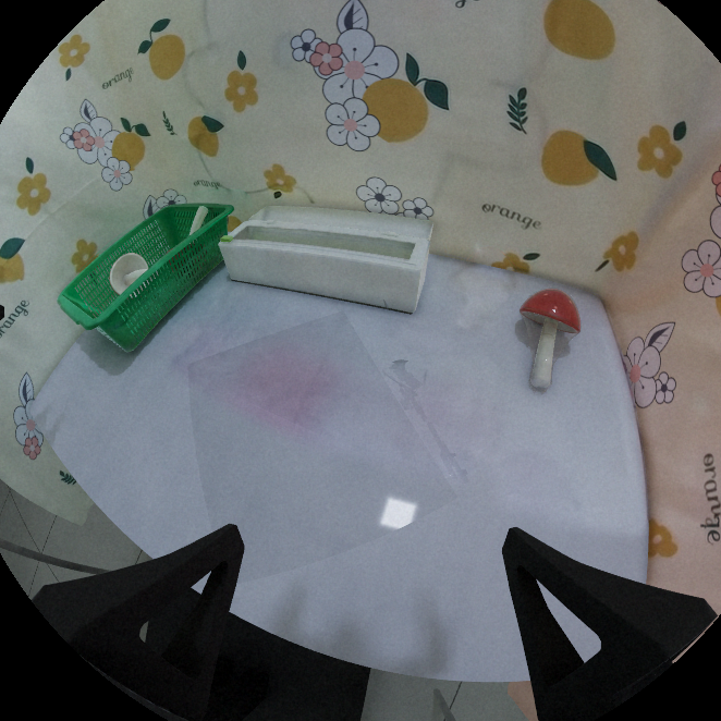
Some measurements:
Teleop question: on the wrist feed, do I drive up or down to aim at the spot at x=428, y=243?
[A] up
[B] down
Answer: A
Tell me how much farther the gripper must advance to line up with the wrapped red mushroom located at x=547, y=334.
[A] 11 inches
[B] 19 inches
[C] 34 inches
Answer: A
Say whether the arm needs to shift left or right to align with the wrapped red mushroom located at x=547, y=334.
[A] right
[B] left
Answer: A
Need the left-right offset of the spot at x=455, y=105 wrt the fingertips.
[A] right 4 inches
[B] left 4 inches
Answer: A
up or down in the cam view to aim at the wrapped red mushroom located at x=547, y=334
[A] up
[B] down
Answer: A
